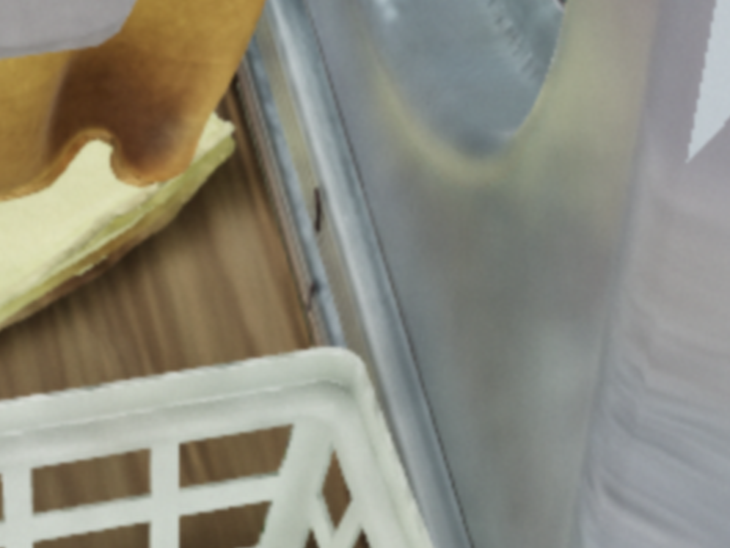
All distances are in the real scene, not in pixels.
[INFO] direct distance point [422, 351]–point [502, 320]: 8 centimetres
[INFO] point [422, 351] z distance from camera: 106 centimetres
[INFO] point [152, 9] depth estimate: 101 centimetres
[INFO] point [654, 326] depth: 90 centimetres
